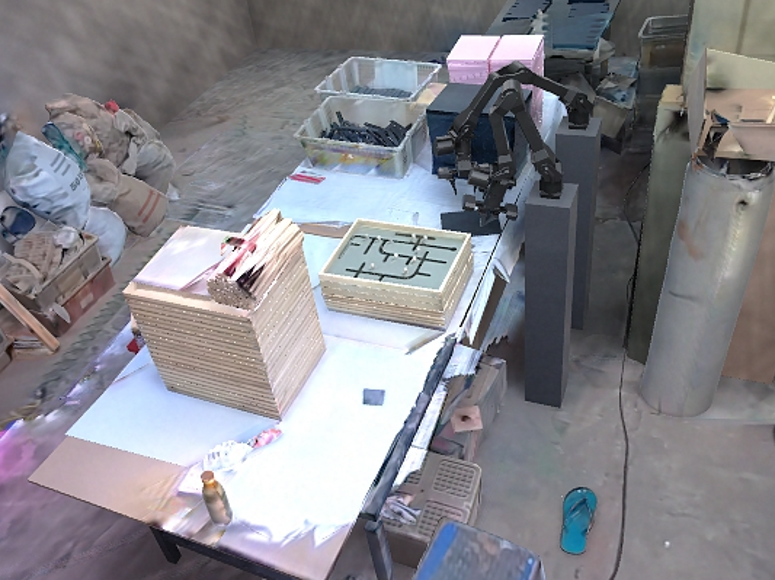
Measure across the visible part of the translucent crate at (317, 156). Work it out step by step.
Physical size ≈ 54.6 cm
Edge pixels: (295, 132), (427, 140)
Apparent size = √((427 − 295)² + (140 − 132)²) = 132 px
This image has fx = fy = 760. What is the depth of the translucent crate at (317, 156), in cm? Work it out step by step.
Depth = focal length × physical size ÷ apparent size = 760 × 54.6 ÷ 132 = 314.4 cm
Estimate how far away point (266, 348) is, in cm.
197.8
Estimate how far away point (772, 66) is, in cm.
243.8
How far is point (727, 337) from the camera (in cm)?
259.7
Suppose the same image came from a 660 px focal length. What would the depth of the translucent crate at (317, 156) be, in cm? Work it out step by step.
Depth = focal length × physical size ÷ apparent size = 660 × 54.6 ÷ 132 = 273.0 cm
